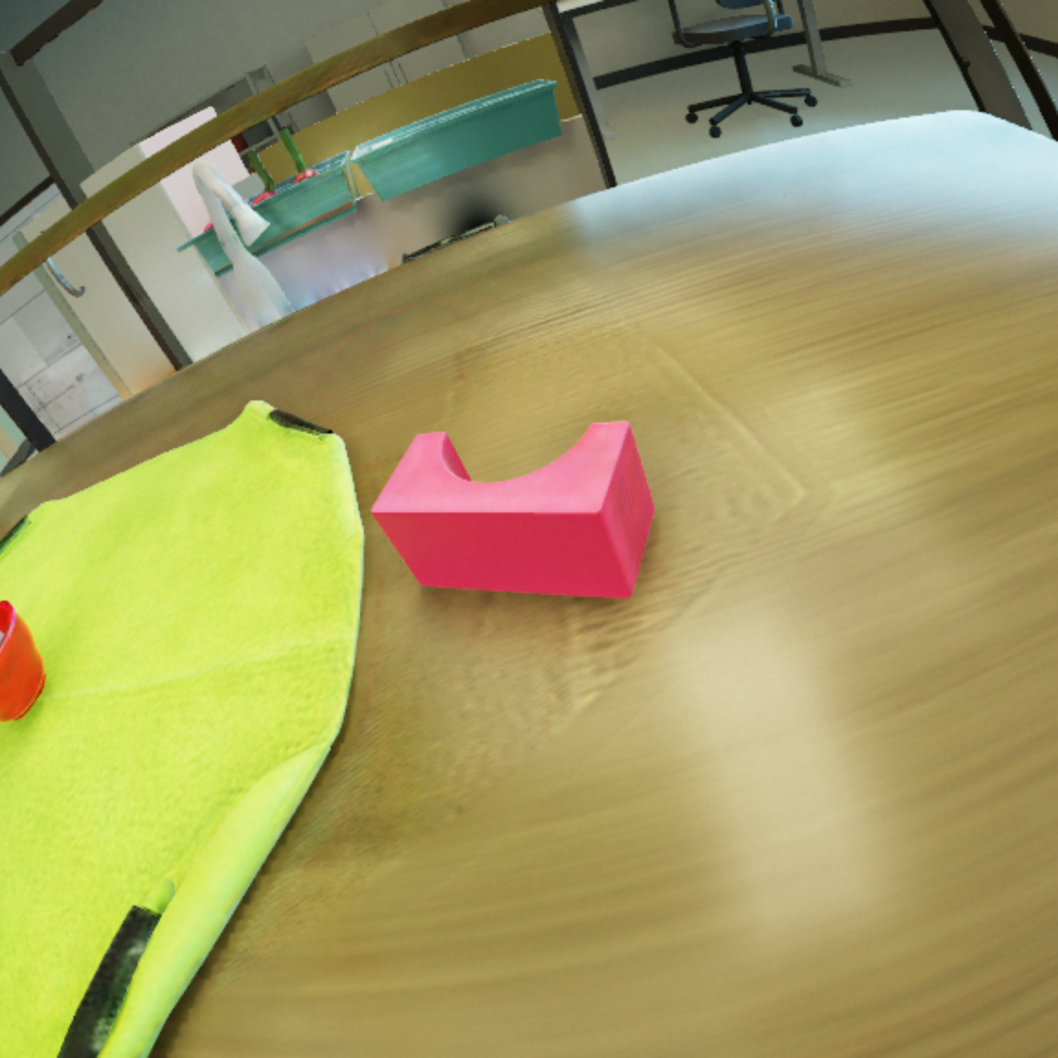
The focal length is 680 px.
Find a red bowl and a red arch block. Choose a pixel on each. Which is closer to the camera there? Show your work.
Red bowl: at (21, 656), depth ≈ 19.1 cm
Red arch block: at (594, 531), depth ≈ 13.8 cm
Comparison: 13.8 < 19.1
Closer: red arch block
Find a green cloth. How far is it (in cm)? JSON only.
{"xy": [151, 832], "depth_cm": 14.6}
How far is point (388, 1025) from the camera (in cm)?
10.1
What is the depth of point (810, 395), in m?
0.179
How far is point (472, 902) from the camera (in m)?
0.115
